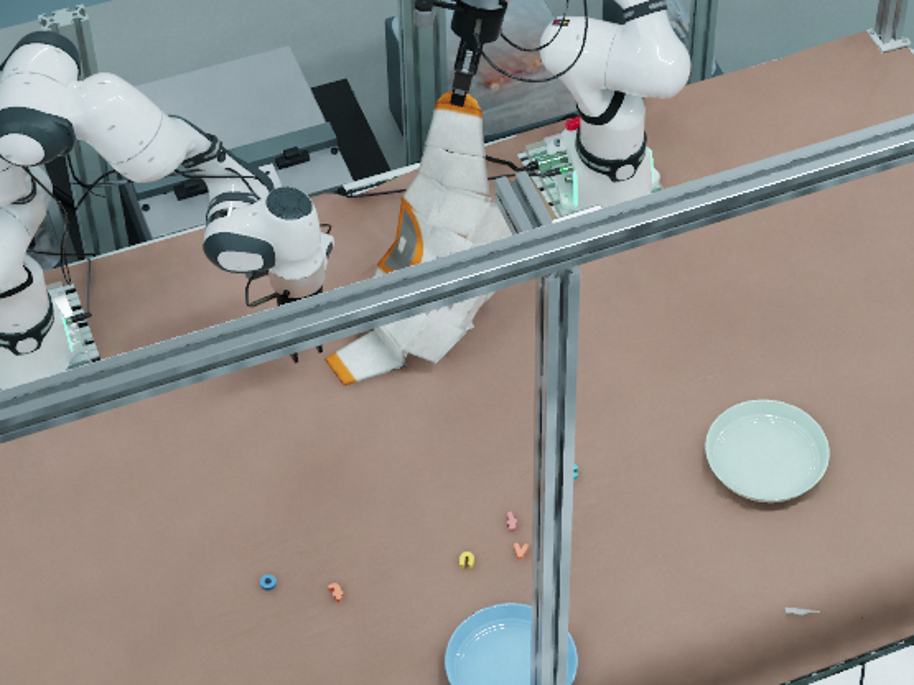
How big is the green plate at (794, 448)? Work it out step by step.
True span ≈ 19.7 cm
Edges: (706, 451), (829, 451)
Span in pixels = 829 - 706 = 123 px
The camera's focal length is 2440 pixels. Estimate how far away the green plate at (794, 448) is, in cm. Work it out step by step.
Distance = focal length · true span / span in pixels = 2440 · 19.7 / 123 = 390.8 cm
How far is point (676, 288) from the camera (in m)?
4.20
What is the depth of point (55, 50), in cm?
358.1
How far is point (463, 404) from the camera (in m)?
4.03
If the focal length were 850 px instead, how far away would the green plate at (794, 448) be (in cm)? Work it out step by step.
Distance = focal length · true span / span in pixels = 850 · 19.7 / 123 = 136.1 cm
